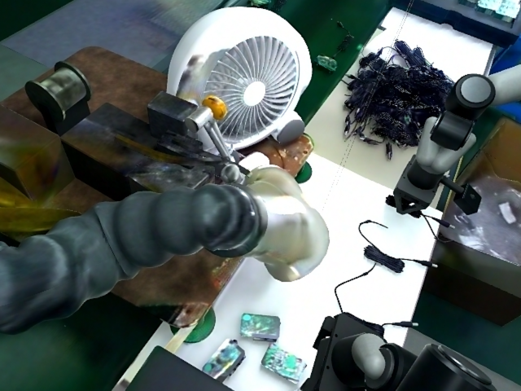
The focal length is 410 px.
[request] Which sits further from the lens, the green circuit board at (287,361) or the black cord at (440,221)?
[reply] The black cord is farther.
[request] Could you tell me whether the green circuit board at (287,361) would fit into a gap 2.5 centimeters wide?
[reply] Nope.
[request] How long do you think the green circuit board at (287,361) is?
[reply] I'd put the green circuit board at (287,361) at 6.5 centimeters.
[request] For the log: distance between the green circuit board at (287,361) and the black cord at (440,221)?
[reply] 41.6 centimeters or so.
